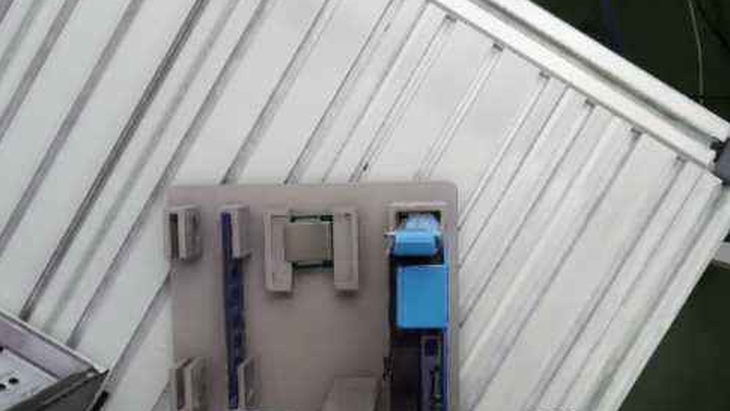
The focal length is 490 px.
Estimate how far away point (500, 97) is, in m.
0.356
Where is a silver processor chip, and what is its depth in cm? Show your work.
Location: (312, 241)
Edge pixels: (307, 215), (310, 267)
Apparent size = √((310 - 307)² + (267 - 215)²) = 52 px
Physical size ≈ 3.7 cm
Distance from the camera = focal length × physical size / apparent size = 490 × 3.7 / 52 = 34.9 cm
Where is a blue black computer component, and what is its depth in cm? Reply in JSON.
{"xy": [425, 288], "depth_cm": 20.4}
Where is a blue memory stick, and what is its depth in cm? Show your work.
Location: (231, 319)
Edge pixels: (230, 213), (237, 401)
Apparent size = √((237 - 230)² + (401 - 213)²) = 188 px
Physical size ≈ 13.1 cm
Distance from the camera = focal length × physical size / apparent size = 490 × 13.1 / 188 = 34.1 cm
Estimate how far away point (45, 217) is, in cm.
35.7
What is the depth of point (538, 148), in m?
0.359
